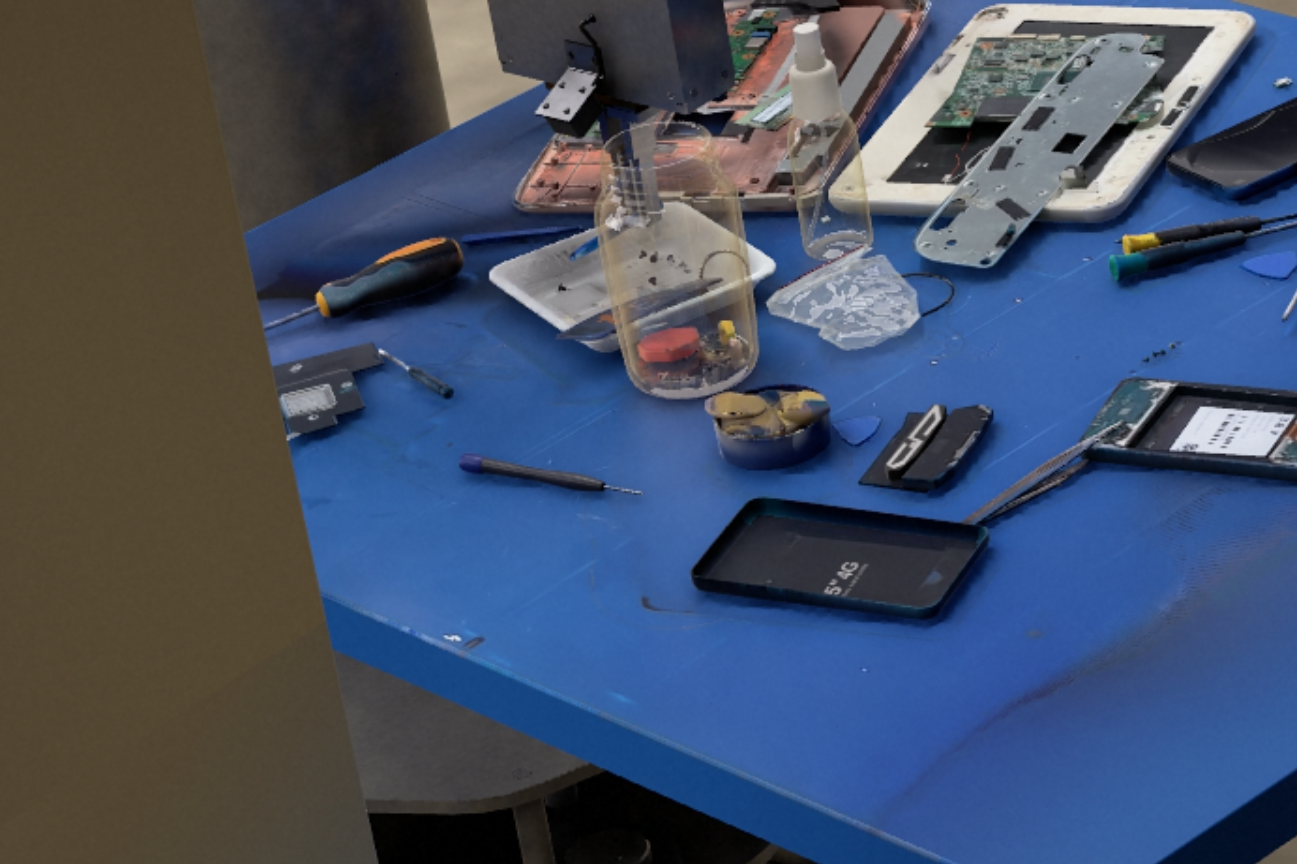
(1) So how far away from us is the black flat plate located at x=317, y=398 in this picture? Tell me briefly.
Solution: Maybe 3.01 m.
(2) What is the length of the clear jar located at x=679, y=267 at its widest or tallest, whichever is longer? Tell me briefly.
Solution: About 0.15 m.
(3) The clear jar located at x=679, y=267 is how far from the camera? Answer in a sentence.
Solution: It's 2.91 m away.
